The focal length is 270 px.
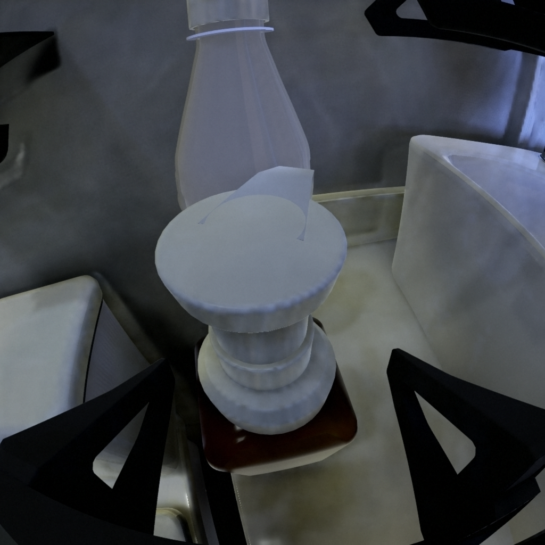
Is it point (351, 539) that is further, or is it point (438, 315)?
point (438, 315)

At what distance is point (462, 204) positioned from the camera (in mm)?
137

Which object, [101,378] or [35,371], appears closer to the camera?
[35,371]

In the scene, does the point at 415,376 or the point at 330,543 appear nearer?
the point at 415,376

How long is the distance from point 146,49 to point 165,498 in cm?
52.8

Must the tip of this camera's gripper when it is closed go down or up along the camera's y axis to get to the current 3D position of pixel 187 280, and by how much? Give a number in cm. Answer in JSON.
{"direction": "up", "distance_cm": 3.9}

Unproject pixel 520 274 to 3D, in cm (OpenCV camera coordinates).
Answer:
(13.0, 0.1, 10.2)

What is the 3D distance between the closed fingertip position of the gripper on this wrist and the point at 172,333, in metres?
0.291

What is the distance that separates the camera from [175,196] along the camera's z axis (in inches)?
8.55

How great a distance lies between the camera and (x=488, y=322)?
5.17 inches

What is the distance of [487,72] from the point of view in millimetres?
167

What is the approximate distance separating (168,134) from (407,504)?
31.6cm

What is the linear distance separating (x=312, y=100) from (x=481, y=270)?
17.2 centimetres

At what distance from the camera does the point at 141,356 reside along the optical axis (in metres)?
0.329

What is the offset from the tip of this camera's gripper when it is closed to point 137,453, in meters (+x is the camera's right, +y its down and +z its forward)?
(-0.054, 0.028, -0.029)

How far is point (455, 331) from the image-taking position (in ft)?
0.549

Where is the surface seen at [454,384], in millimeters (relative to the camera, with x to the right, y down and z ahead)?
(54, 33, 64)

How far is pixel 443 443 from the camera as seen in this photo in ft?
0.482

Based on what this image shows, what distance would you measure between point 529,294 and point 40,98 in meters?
0.338

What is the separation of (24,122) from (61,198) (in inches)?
3.07

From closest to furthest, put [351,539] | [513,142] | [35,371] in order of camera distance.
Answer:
[351,539] → [35,371] → [513,142]

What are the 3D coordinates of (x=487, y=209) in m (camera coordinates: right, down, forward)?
(0.121, -0.035, 0.118)

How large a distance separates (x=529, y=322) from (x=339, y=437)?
11.9 centimetres

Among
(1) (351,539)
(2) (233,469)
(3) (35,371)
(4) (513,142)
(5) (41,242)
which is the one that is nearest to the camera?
(2) (233,469)

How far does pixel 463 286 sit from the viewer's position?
0.152 meters

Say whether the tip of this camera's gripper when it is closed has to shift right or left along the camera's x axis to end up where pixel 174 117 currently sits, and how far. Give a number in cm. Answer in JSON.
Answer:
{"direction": "left", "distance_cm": 7.6}

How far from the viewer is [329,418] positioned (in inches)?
3.23
